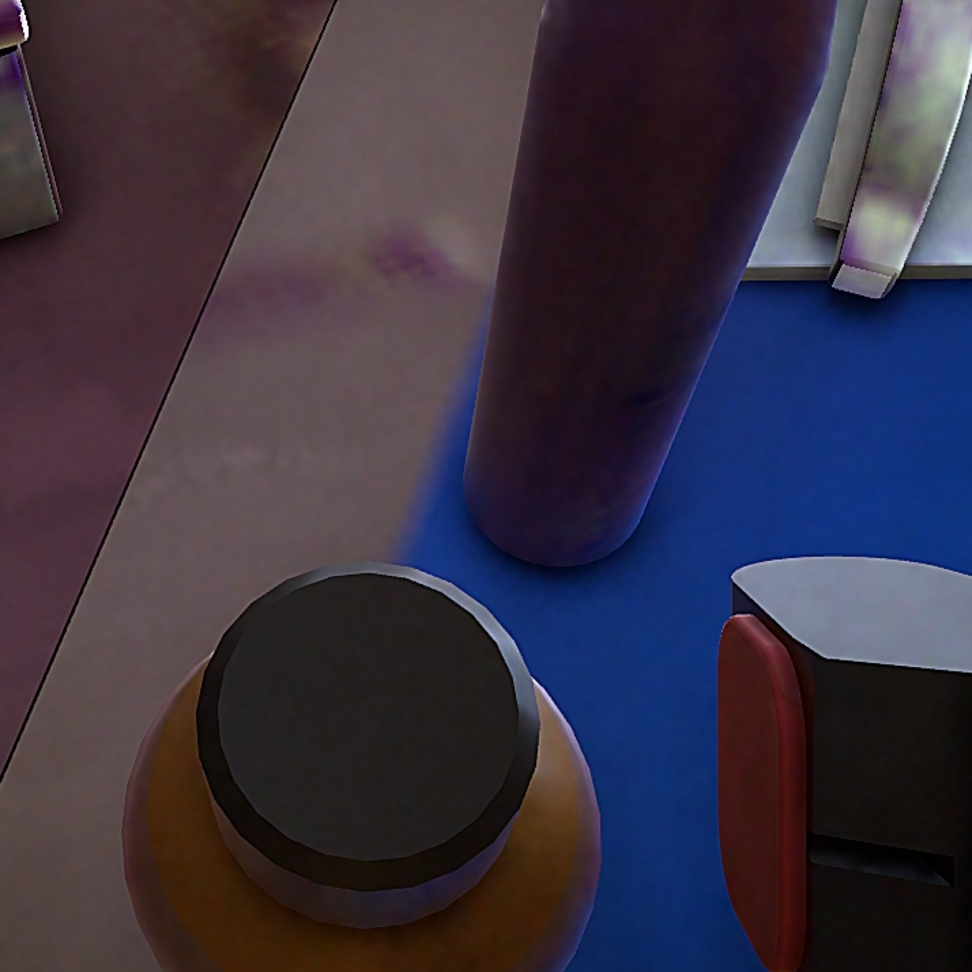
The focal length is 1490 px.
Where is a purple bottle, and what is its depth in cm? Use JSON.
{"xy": [641, 134], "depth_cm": 16.0}
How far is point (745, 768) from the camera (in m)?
0.159
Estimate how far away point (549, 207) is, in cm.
17.9
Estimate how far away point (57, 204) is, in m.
0.294
